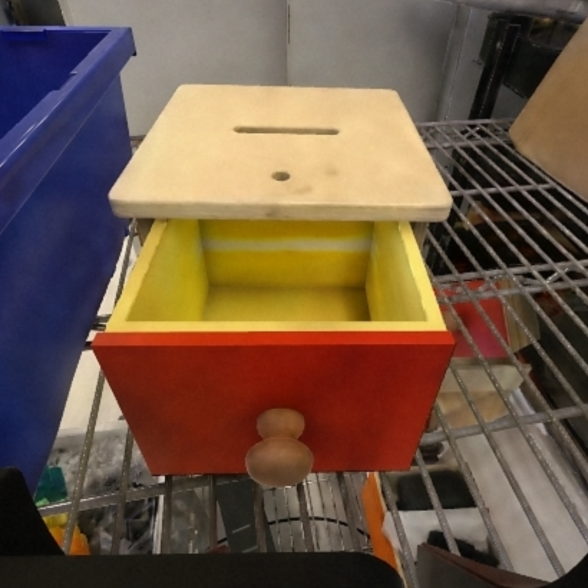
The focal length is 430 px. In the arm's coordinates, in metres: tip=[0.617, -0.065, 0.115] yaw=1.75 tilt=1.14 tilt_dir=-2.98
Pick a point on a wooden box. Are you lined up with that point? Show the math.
Wooden box: pixel (251, 363)
Where the gripper would land, going straight down: below the image
Offset right in the image ≈ -0.025 m
Offset up in the image ≈ 0.042 m
Image right, in the arm's axes = (cos(yaw), sin(yaw)) = (cos(1.75), sin(1.75)) = (-0.178, 0.984)
Image up, in the arm's axes = (-sin(yaw), cos(yaw)) = (-0.984, -0.178)
Move = offset right · image right + offset up · image up = -0.025 · (-0.178, 0.984) + 0.042 · (-0.984, -0.178) = (-0.037, -0.032) m
New position = tip + move = (0.617, -0.065) + (-0.037, -0.032) = (0.580, -0.097) m
Distance to move = √((-0.037)² + (-0.032)²) = 0.049 m
Lined up (within 0.02 m)? 0.049 ≥ 0.02, so no
